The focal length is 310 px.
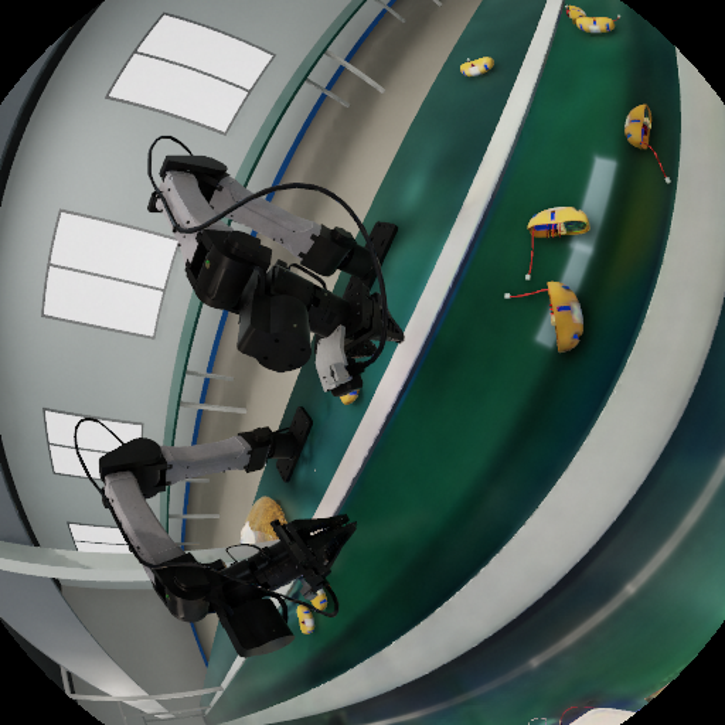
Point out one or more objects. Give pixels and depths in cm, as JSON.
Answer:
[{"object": "yellow shell", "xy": [572, 313], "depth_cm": 29.6}, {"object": "white rail", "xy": [429, 312], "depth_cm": 47.7}]

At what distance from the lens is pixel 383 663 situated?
15.49 inches

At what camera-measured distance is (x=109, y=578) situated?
32.0 cm

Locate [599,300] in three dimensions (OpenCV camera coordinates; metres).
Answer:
(0.286, -0.074, 0.288)

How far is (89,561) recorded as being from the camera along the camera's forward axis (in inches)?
11.84

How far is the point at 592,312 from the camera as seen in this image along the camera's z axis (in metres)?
0.294

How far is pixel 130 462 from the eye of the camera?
0.364 meters

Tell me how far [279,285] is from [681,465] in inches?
19.35

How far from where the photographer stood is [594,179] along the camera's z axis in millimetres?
288

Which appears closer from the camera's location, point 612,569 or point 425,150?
point 612,569

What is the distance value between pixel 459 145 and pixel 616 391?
0.511 metres

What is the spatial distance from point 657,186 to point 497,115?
330 millimetres

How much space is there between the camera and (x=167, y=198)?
0.320m

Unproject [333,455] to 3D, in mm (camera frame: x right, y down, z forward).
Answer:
(-60, 190, 608)

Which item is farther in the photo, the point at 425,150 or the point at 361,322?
the point at 425,150

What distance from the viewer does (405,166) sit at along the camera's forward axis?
581mm

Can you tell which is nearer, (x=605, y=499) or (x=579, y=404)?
(x=605, y=499)

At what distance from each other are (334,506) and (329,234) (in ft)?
1.712
